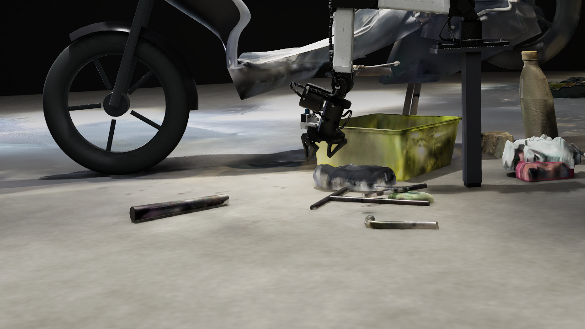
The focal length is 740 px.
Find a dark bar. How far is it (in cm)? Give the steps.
Location: (189, 203)
Edge pixels: (129, 214), (228, 197)
Span in the image = √((228 − 129)² + (214 − 197)²) = 100 px
Physical span ≈ 27.8 cm
Depth = focal length × physical span ÷ span in the image = 740 × 27.8 ÷ 100 = 205.7 cm
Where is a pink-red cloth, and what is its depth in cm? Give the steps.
Location: (539, 170)
Edge pixels: (515, 170), (573, 173)
Span in the image = √((573 − 515)² + (173 − 170)²) = 58 px
Physical span ≈ 16.5 cm
Depth = focal length × physical span ÷ span in the image = 740 × 16.5 ÷ 58 = 210.5 cm
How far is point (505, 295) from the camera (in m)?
1.236
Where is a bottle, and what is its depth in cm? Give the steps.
Location: (538, 89)
Edge pixels: (519, 102), (552, 97)
Span in the image = √((552 − 519)² + (102 − 97)²) = 33 px
Physical span ≈ 10.1 cm
Depth = focal length × physical span ÷ span in the image = 740 × 10.1 ÷ 33 = 226.5 cm
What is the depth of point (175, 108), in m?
2.548
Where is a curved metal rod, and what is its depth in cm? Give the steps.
Location: (408, 224)
Edge pixels: (364, 220), (437, 228)
Span in the image = √((437 − 364)² + (228 − 220)²) = 73 px
Physical span ≈ 16.9 cm
Depth = focal length × physical span ÷ span in the image = 740 × 16.9 ÷ 73 = 171.3 cm
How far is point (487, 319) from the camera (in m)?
1.140
